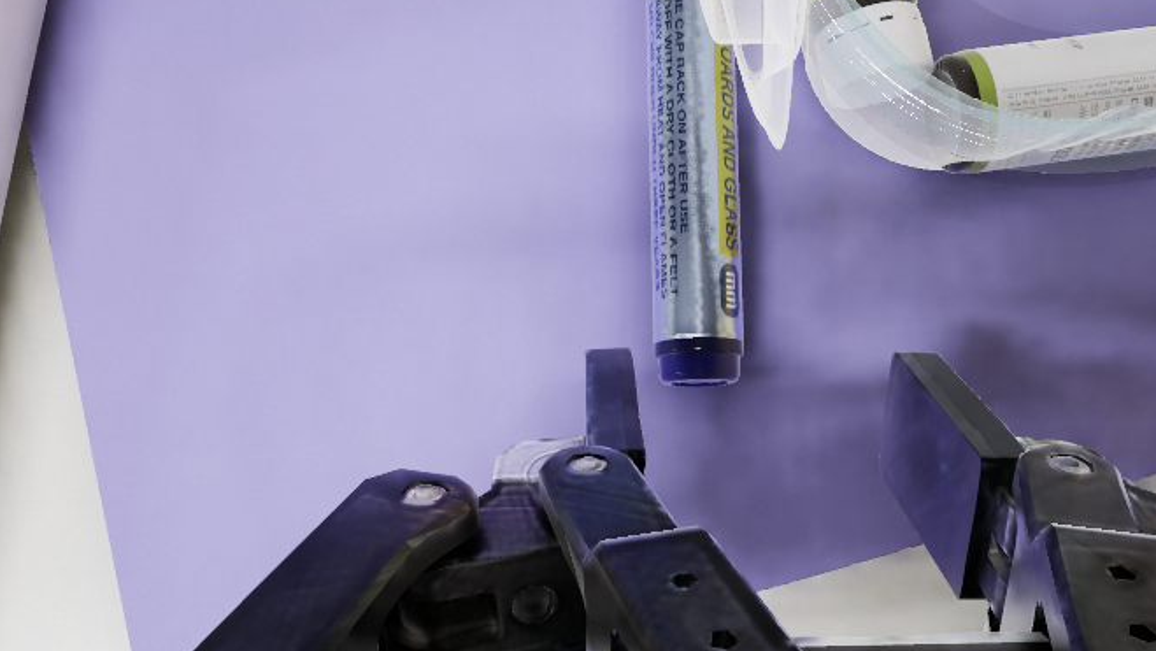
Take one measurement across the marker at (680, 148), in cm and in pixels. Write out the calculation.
True size ≈ 1.7 cm
Edge pixels: (649, 149), (738, 147)
Size in the image = √((738 − 649)² + (149 − 147)²) = 89 px
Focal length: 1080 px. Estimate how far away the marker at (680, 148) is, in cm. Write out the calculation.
Distance = focal length × true size / size in the image = 1080 × 1.7 / 89 = 20.6 cm
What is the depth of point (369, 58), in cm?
22.4
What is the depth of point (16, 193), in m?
0.219
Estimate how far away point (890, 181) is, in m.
0.225
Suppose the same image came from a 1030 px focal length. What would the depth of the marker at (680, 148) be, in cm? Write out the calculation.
Distance = focal length × true size / size in the image = 1030 × 1.7 / 89 = 19.7 cm
